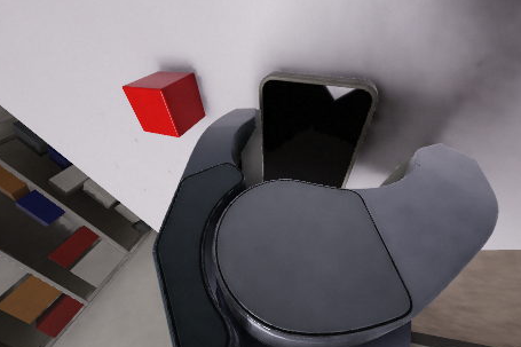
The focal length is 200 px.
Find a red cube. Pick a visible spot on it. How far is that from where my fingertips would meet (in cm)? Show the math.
Where the fingertips would meet: at (279, 144), depth ≈ 15.5 cm
Red cube: at (162, 112), depth ≈ 15.2 cm
Ahead = object depth - fingertip depth = 15.2 - 15.5 = -0.3 cm
Right of the fingertips ≈ -8.9 cm
Down from the fingertips ≈ -2.4 cm
Straight-line distance = sqrt(ahead^2 + right^2 + down^2) = sqrt((-0.3)^2 + (-8.9)^2 + (-2.4)^2) = 9.2 cm
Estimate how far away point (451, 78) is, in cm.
10.8
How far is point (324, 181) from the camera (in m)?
0.172
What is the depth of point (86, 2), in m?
0.165
